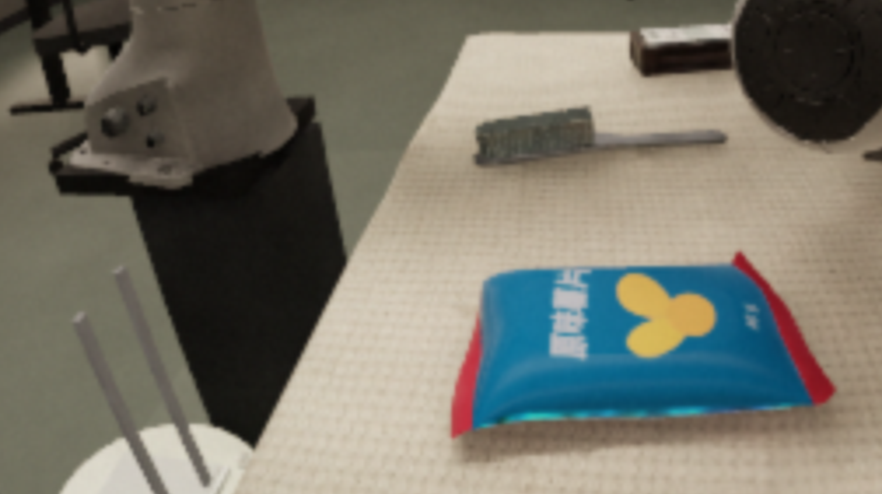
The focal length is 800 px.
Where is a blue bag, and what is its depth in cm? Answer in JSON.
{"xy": [519, 362], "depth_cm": 36.6}
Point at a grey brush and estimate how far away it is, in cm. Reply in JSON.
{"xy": [495, 134], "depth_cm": 61.8}
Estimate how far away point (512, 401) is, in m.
0.355
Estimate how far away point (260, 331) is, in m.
0.708
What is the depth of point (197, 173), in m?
0.621
